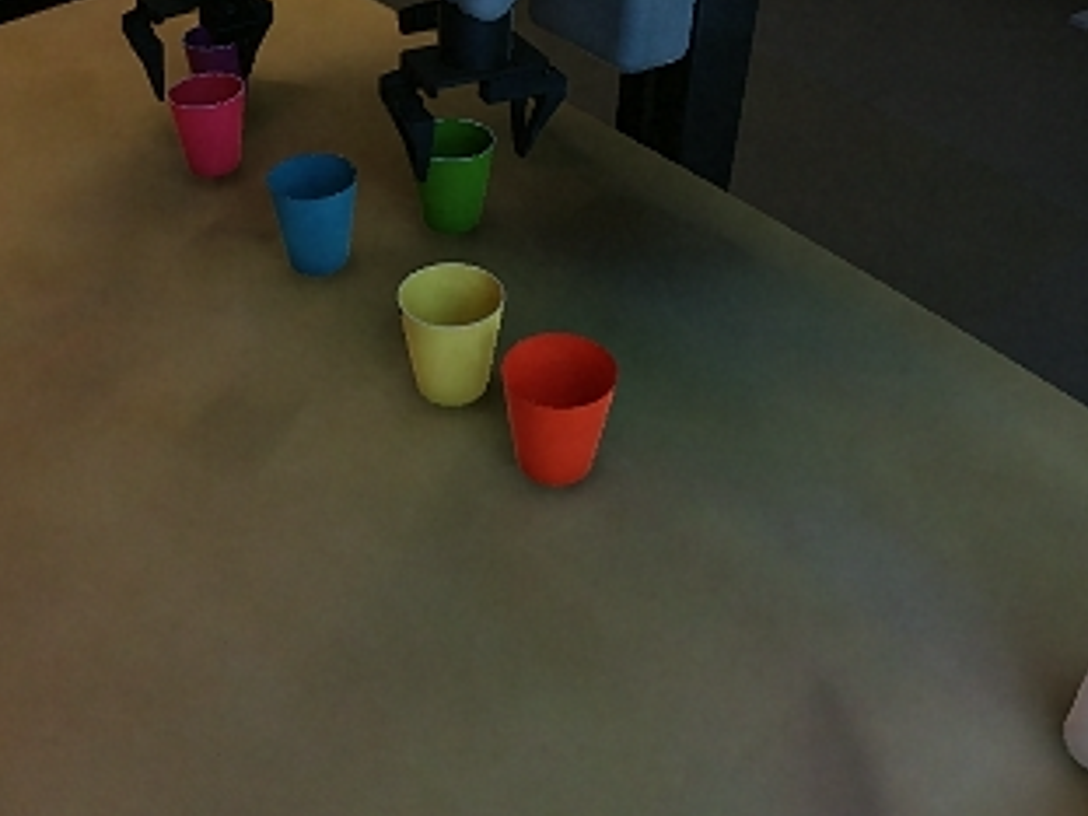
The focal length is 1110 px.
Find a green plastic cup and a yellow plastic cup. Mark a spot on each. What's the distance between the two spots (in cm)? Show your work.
Green plastic cup: at (449, 183), depth ≈ 95.7 cm
Yellow plastic cup: at (442, 334), depth ≈ 76.7 cm
Offset across the image ≈ 14.1 cm
Depth offset = 95.7 − 76.7 = 19.0 cm
Distance = √(offset across the image² + depth offset²) = √(14.1² + 19.0²) = 23.7 cm
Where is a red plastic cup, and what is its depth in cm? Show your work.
Location: (557, 443)
Opposite edges: (529, 475), (570, 335)
Size in pixels = √((570 − 529)² + (475 − 335)²) = 146 px
True size ≈ 10.2 cm
Distance = focal length × true size ÷ size in pixels = 1110 × 10.2 ÷ 146 = 77.5 cm
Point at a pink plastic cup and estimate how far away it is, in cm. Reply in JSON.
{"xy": [208, 124], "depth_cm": 99.0}
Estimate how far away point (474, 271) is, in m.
0.823
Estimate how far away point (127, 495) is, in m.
0.714
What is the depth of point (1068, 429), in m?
0.888
